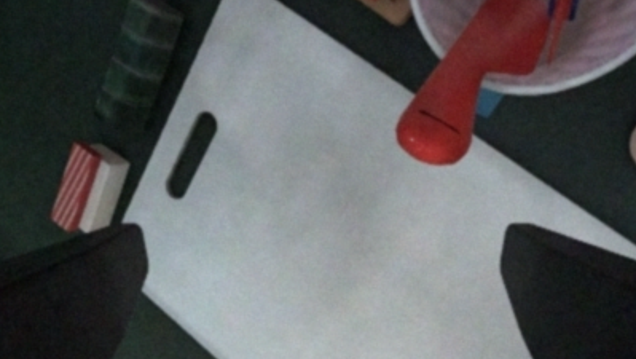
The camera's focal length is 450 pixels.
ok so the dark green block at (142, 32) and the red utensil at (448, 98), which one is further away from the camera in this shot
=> The dark green block.
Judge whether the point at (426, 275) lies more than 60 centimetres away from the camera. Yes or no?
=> No.
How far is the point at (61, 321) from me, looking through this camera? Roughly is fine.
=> Around 6 centimetres.
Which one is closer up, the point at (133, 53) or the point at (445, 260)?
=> The point at (445, 260).
